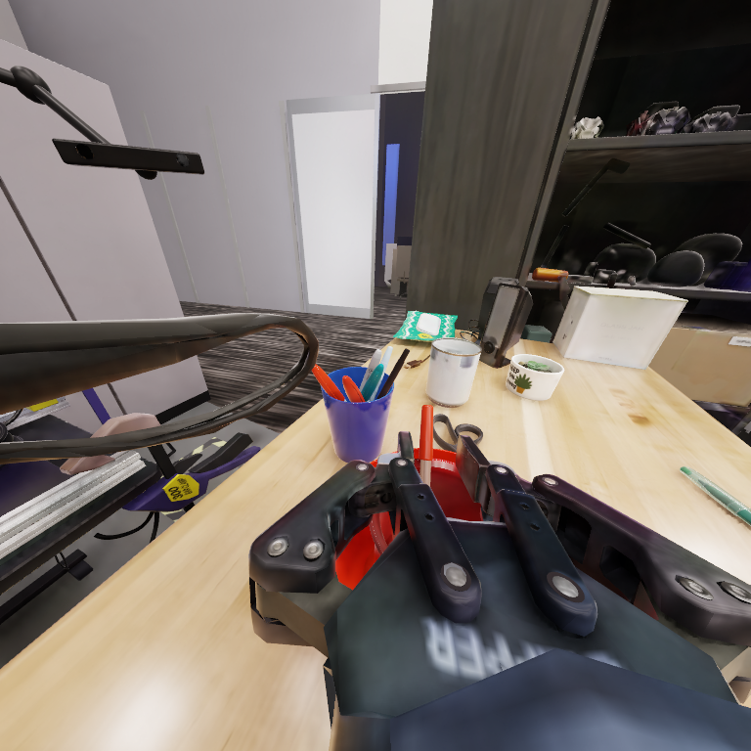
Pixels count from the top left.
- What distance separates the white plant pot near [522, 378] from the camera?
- 41.8 cm
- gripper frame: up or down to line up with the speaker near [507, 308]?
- up
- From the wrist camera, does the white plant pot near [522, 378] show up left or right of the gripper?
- right
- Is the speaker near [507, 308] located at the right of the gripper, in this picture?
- yes
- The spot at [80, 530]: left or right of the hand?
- left
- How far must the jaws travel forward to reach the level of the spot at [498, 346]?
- 38.7 cm
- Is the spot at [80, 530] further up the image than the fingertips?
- no
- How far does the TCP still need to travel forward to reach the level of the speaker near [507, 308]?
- 37.5 cm
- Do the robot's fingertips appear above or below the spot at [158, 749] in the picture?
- above
